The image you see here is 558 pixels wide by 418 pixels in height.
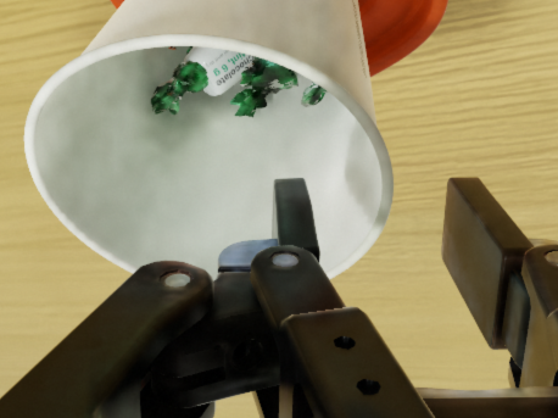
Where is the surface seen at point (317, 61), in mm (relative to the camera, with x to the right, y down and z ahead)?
(8, -32, 150)

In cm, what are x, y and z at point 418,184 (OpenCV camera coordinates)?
(8.1, -1.5, 42.1)

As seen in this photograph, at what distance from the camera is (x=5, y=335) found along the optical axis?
61.5cm

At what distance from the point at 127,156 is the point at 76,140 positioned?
23mm

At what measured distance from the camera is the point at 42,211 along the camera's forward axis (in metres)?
0.486

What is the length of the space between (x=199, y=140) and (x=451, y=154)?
0.208m

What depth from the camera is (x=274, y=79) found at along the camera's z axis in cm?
21.5

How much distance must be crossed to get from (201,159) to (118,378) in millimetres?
136

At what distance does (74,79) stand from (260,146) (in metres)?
0.072

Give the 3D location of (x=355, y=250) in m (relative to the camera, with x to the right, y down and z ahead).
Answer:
(0.019, 0.010, 0.183)

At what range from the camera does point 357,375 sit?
92 millimetres

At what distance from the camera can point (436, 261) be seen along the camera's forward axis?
46.9 centimetres

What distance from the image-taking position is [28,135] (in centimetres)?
16.5

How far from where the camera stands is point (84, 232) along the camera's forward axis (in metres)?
0.192

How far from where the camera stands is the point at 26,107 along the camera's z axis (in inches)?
16.36

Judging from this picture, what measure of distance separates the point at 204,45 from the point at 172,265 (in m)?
0.045

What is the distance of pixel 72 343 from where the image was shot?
10.3cm

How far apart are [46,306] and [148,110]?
1.287ft
